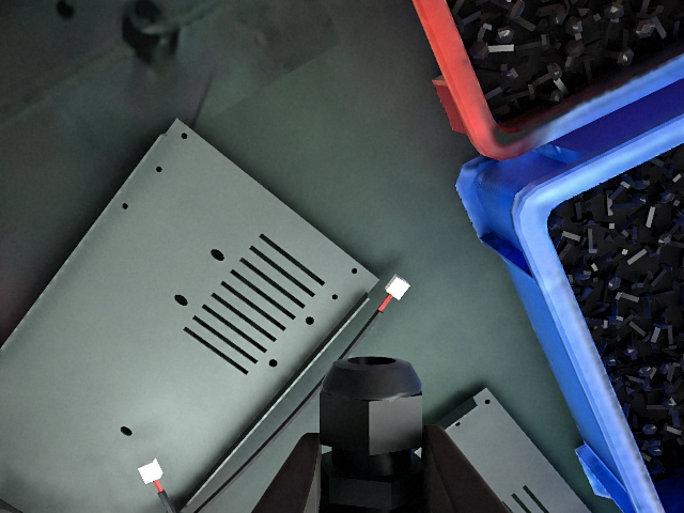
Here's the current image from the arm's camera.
what is distance of the surface at x=643, y=313 to the camera
(in cm) A rough figure will do. Return JSON. Answer: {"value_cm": 27}
How far does the surface at x=183, y=309 lie from the point of view of this shot? (in cm) A rough figure will do. Return JSON. Answer: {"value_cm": 27}
Does the surface at x=409, y=231 fall at a range of less than 40 centimeters from the camera? Return JSON. Answer: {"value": true}
